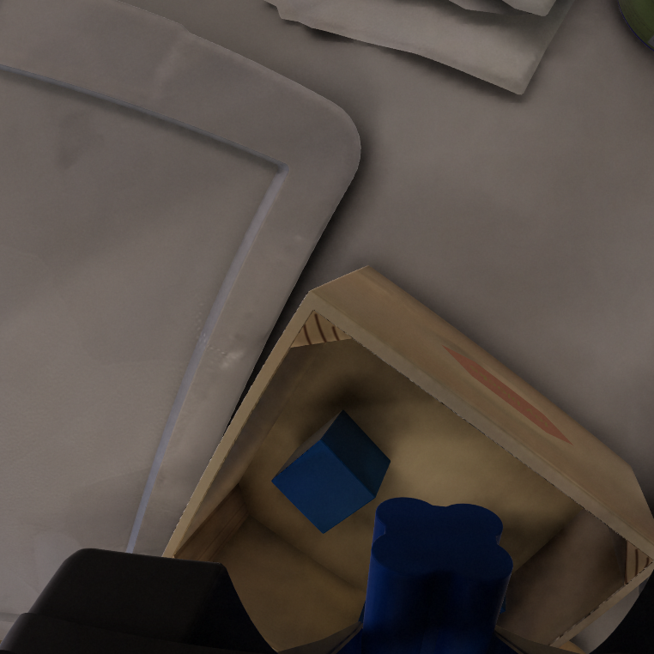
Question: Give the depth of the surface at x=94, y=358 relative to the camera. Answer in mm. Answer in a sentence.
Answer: The surface at x=94, y=358 sits about 185 mm away.

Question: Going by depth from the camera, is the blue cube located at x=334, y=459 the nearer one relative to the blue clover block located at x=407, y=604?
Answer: No

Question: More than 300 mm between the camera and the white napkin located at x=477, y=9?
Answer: No

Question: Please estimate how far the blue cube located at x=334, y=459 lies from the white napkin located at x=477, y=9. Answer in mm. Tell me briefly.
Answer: ~166 mm

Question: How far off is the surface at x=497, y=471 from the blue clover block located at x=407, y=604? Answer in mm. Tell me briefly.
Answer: Estimated: 94 mm.

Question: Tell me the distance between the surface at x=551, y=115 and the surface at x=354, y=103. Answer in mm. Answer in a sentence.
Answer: I get 70 mm.

